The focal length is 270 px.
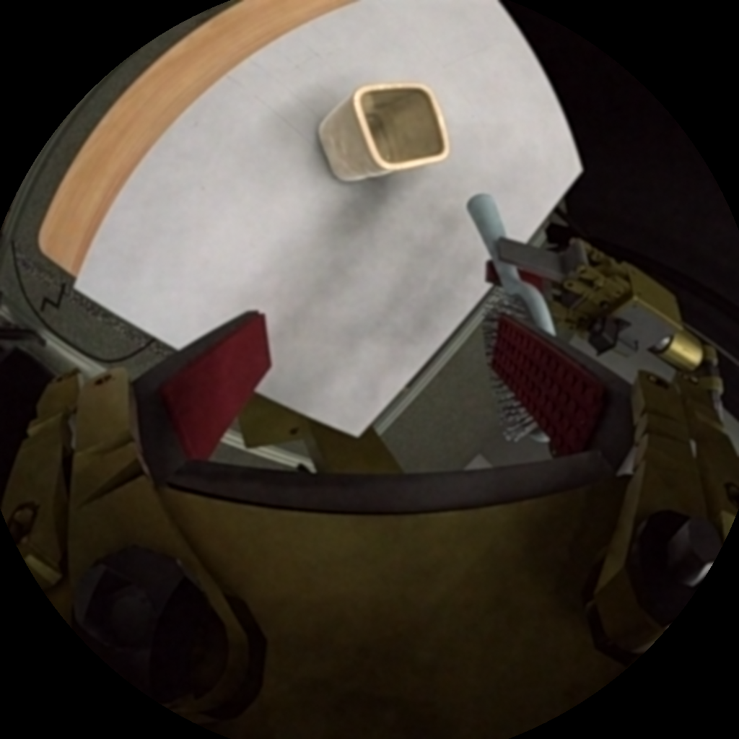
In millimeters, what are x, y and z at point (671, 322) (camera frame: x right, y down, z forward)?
(282, -44, 137)

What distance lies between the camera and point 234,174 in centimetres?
20.2

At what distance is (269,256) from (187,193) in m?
0.119

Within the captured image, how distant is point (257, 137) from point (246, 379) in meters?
0.275

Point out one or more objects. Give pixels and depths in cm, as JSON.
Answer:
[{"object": "beige square cup", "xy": [364, 129], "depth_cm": 14.7}, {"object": "light blue hairbrush", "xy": [531, 306], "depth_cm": 15.4}]

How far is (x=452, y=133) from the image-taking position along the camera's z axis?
26.1 centimetres

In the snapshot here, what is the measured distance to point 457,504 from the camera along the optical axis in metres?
0.023

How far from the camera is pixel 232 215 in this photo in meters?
0.225

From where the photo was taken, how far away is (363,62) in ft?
0.555

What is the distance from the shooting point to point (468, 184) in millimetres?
314

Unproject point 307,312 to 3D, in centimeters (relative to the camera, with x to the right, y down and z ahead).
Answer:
(-7.5, -7.0, 32.2)

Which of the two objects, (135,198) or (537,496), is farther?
(135,198)

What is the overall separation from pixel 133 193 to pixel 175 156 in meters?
0.057

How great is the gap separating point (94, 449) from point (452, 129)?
0.437m

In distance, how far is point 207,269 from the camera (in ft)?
0.793

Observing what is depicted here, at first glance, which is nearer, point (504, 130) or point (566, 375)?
point (566, 375)

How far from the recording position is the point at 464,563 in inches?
0.64
